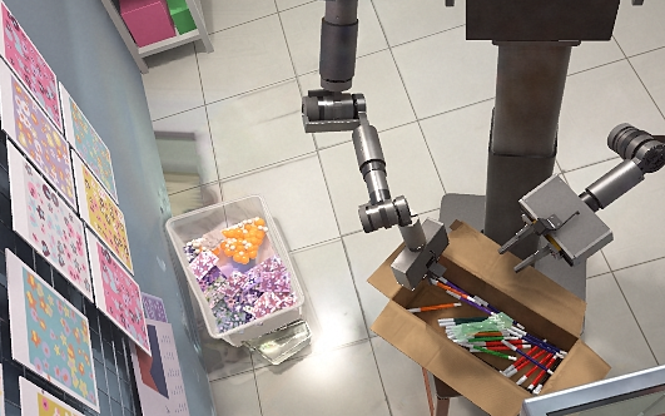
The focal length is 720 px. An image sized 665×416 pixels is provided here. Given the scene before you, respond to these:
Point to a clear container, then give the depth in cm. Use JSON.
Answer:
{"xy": [274, 346], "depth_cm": 244.3}

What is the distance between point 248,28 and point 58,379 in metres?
2.41

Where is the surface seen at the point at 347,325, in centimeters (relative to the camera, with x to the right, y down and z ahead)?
(5.0, 39.9, 244.7)

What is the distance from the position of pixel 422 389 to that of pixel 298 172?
0.97 metres

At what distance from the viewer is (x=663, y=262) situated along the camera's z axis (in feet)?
7.87

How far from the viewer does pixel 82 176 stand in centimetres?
161.1

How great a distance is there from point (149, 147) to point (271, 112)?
1.714 feet

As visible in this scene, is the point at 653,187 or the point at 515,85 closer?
the point at 515,85

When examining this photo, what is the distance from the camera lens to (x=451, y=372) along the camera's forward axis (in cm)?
168.9

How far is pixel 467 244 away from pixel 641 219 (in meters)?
0.94

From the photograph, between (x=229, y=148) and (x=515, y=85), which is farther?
(x=229, y=148)

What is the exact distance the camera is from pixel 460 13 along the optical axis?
122.25 inches

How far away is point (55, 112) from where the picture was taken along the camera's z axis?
1611 mm

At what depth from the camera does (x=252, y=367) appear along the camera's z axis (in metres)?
2.42

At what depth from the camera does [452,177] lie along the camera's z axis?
2690mm

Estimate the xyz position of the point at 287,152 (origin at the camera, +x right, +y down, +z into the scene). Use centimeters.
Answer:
(-18.1, -22.1, 287.0)

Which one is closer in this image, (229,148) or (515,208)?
(515,208)

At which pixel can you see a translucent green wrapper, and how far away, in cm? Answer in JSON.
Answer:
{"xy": [463, 331], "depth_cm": 183.2}

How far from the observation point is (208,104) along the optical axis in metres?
3.07
